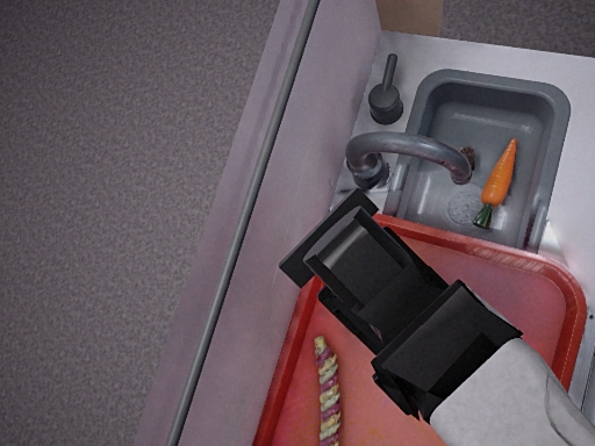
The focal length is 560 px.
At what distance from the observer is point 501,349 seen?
285mm

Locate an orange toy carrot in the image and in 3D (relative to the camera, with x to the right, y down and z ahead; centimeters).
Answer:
[502, 177], at (25.1, -5.6, 68.4)

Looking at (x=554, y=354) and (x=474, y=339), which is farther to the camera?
(x=554, y=354)

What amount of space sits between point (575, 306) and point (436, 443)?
8.11 inches

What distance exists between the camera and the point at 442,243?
2.100ft

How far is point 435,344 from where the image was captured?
312 millimetres

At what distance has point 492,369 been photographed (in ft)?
0.92

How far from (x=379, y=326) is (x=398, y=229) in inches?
12.03

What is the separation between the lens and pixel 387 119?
2.262 feet

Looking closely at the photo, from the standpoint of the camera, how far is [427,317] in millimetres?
324

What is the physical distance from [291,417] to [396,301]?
34.1 cm

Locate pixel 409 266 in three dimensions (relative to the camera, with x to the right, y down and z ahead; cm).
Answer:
(7.2, 2.8, 35.9)

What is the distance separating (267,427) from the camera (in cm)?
63.6

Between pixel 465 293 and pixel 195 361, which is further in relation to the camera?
pixel 195 361

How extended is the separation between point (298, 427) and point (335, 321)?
0.13 metres

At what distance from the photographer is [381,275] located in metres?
0.36

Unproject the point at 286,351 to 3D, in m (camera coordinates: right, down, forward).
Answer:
(-0.013, 0.149, 0.649)

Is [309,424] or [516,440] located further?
[309,424]

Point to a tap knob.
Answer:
(388, 102)
